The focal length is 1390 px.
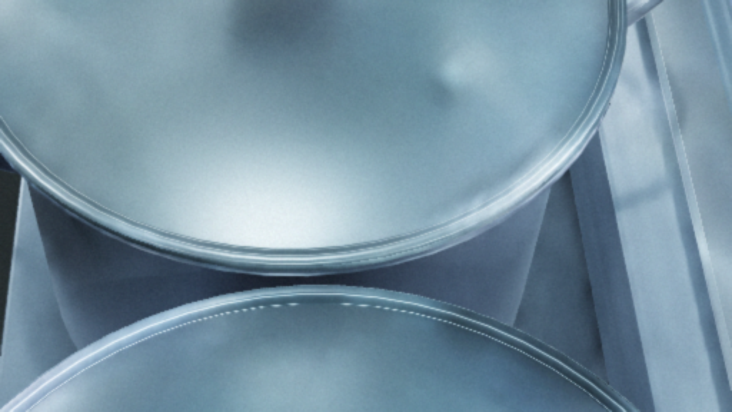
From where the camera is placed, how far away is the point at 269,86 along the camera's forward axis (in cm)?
52.9

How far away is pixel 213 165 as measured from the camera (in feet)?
1.686

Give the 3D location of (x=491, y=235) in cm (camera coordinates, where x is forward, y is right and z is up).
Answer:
(56.4, 5.1, -1.2)

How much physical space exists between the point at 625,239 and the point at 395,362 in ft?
0.843

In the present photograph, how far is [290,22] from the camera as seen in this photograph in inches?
21.46

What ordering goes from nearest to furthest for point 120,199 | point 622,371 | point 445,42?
point 120,199
point 445,42
point 622,371

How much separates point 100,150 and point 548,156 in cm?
16.9

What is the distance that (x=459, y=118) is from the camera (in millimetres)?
530

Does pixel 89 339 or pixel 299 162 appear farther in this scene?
pixel 89 339

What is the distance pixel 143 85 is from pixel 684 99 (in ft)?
0.925

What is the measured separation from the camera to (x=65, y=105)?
530 mm

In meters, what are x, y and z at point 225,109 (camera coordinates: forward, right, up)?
(0.524, -0.053, 0.036)

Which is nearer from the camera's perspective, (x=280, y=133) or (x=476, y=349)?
(x=476, y=349)

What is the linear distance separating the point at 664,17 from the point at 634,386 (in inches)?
7.49

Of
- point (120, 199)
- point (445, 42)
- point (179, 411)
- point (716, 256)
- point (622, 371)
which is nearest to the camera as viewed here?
point (179, 411)

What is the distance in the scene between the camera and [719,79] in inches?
26.55

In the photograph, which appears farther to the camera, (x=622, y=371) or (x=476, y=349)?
(x=622, y=371)

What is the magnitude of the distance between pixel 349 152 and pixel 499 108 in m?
0.063

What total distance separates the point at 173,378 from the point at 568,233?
0.347 meters

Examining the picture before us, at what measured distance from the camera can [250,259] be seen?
0.497 m

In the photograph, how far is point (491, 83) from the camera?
54.0 centimetres

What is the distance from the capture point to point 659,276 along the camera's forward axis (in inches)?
26.61

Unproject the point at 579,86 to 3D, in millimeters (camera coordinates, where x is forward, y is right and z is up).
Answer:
(549, 85, 47)
